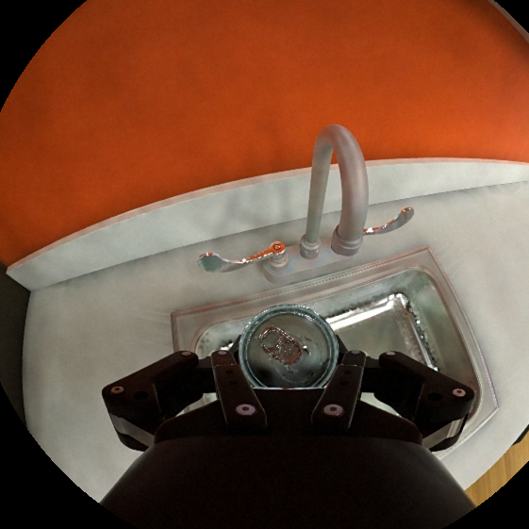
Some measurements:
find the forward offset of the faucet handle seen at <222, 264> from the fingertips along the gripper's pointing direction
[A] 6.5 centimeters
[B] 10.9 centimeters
[B] 10.9 centimeters
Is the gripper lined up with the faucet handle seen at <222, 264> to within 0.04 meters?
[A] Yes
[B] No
[B] No
